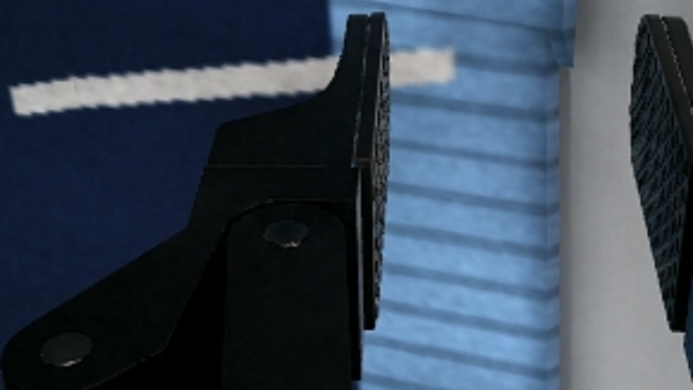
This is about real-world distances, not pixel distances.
**how far apart the spot at pixel (500, 221) and the spot at pixel (517, 331)**
I get 1.8 centimeters.

**Need depth of the spot at pixel (235, 187) from the camera.**
Approximately 12.7 centimeters.

**How far from the camera would you say the spot at pixel (569, 221) is?**
Roughly 19.4 centimeters.

**What's the distance from my viewpoint to the spot at pixel (142, 17)?**
That's 20.2 centimeters.

**So how far away from us is the spot at pixel (225, 113) in this picture?**
Looks like 20.4 centimeters.

**How far does the spot at pixel (500, 288) lie from the point of view of this shot?**
It's 19.8 centimeters away.

**Checking: how far is the spot at pixel (517, 331) from my camera right now?**
Roughly 20.0 centimeters.

